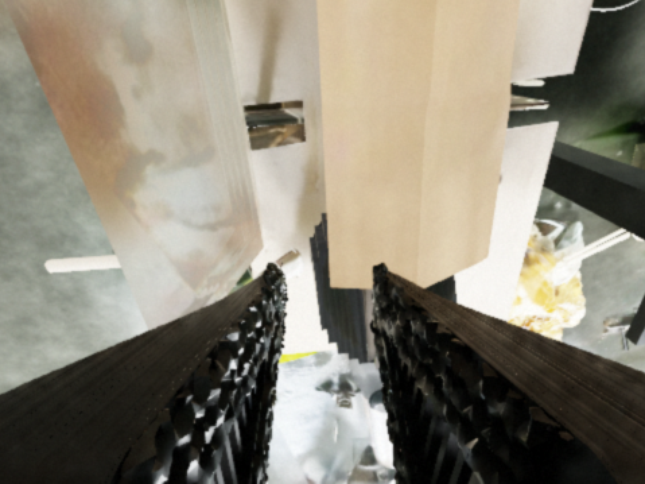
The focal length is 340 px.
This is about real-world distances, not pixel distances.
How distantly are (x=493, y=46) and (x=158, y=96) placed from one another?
0.141 m

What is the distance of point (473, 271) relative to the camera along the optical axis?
0.272 metres

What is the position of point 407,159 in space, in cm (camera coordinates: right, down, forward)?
(3.3, -3.3, 13.3)

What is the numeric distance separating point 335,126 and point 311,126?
0.074m

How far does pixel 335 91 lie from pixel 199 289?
0.466ft

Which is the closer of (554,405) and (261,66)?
(554,405)

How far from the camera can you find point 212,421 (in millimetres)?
39

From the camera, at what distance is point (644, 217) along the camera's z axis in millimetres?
312

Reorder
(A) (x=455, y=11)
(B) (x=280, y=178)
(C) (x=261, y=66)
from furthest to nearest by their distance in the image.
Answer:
(B) (x=280, y=178)
(C) (x=261, y=66)
(A) (x=455, y=11)

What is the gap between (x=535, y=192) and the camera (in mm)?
241

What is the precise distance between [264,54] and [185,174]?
0.080 metres

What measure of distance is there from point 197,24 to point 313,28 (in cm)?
6.6

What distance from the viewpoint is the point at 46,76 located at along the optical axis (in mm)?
145

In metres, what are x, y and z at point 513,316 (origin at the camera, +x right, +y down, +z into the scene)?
(0.446, 0.172, 0.791)

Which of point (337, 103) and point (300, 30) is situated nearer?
point (337, 103)

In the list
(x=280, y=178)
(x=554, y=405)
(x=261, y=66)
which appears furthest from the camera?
(x=280, y=178)

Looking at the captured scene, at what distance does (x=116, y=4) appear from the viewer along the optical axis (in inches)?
5.29

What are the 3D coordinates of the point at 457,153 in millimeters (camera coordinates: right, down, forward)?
(54, -36, 136)

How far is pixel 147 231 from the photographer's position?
0.606 feet

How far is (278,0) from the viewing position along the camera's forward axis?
0.173m

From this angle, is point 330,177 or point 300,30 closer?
point 330,177

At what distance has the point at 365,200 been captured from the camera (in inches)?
5.74

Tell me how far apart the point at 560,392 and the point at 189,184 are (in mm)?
174
